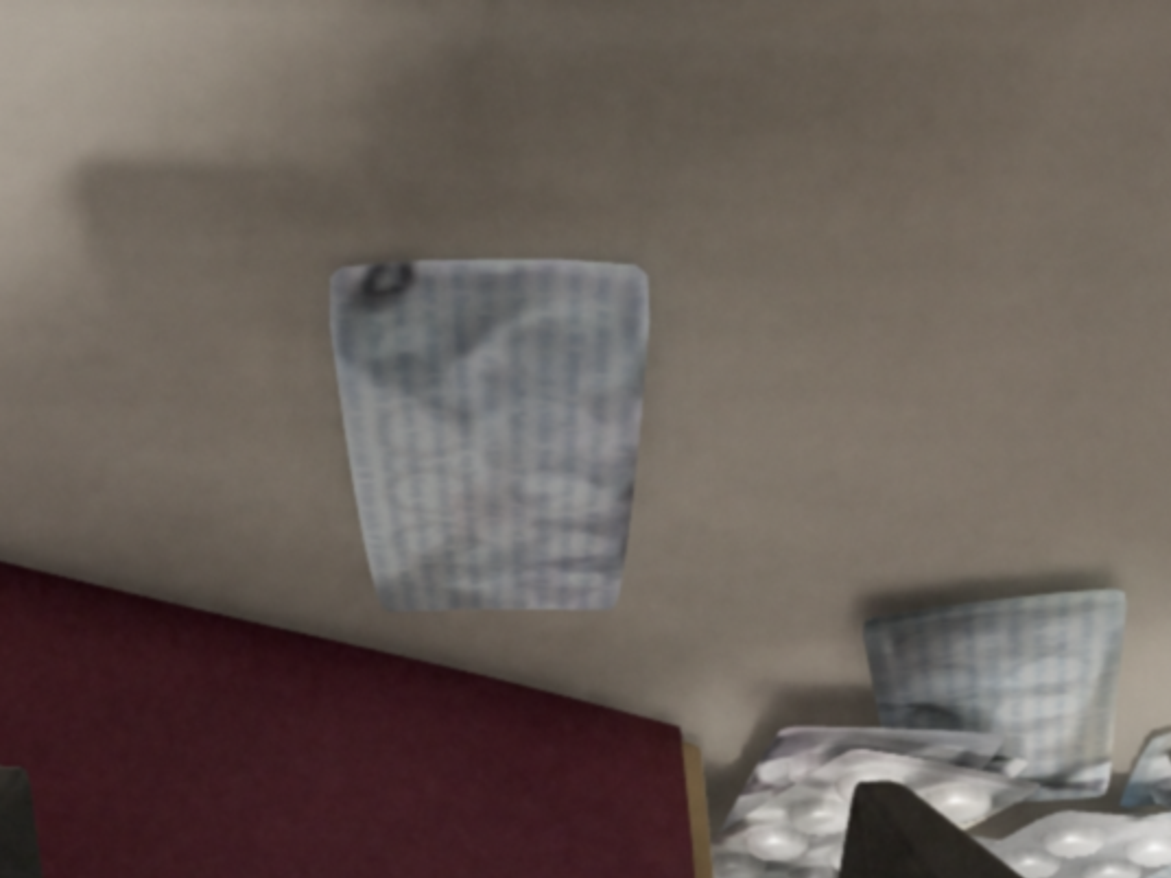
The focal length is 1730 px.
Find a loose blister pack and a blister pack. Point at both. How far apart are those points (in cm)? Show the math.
Loose blister pack: pixel (542, 492), depth ≈ 20.6 cm
Blister pack: pixel (1047, 857), depth ≈ 29.9 cm
Offset in the image plane ≈ 11.3 cm
Depth offset = 29.9 − 20.6 = 9.3 cm
Total distance = √(offset in the image plane² + depth offset²) = √(11.3² + 9.3²) = 14.6 cm
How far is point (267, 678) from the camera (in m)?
0.244
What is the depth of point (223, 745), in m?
0.234
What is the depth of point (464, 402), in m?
0.191
